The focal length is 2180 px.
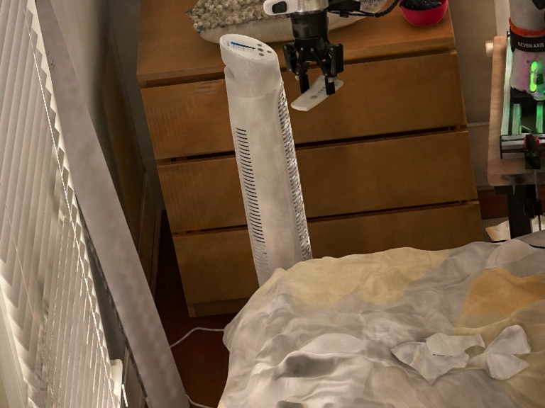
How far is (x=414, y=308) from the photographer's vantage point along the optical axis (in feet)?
14.766

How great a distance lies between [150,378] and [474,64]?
143.1 centimetres

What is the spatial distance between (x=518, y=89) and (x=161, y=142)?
980 mm

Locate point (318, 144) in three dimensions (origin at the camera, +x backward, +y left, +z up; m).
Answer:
(-5.779, -0.121, 0.159)

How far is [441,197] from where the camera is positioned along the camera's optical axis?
5.514 metres

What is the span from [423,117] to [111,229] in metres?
0.908

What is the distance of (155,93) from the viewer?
17.505ft

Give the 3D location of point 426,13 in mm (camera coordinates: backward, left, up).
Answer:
(-5283, -374, 462)

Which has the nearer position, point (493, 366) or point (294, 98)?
point (493, 366)

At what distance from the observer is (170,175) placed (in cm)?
546.4

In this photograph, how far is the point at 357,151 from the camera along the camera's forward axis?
17.836ft

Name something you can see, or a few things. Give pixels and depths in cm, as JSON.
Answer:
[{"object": "white tower fan", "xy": [255, 151], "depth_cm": 499.2}, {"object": "white remote control", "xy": [301, 101], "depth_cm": 439.7}, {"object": "crumpled white napkin", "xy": [496, 362], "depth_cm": 428.3}, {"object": "pink bowl", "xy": [429, 15], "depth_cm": 528.8}]

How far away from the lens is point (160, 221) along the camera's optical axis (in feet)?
20.081

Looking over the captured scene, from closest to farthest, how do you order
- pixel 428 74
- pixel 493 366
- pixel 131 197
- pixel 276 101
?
pixel 493 366 → pixel 276 101 → pixel 428 74 → pixel 131 197

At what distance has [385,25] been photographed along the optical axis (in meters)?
5.351

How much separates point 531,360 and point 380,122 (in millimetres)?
1232

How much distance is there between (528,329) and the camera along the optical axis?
14.460 ft
